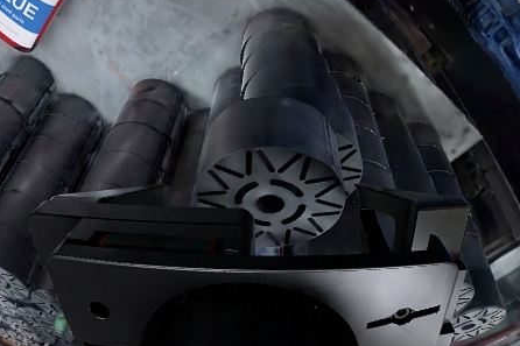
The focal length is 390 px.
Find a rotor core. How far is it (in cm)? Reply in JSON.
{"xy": [283, 184], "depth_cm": 18.4}
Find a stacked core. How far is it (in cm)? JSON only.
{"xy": [9, 90], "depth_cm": 35.9}
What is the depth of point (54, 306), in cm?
30.6
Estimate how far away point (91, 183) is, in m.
0.31
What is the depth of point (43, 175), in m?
0.35
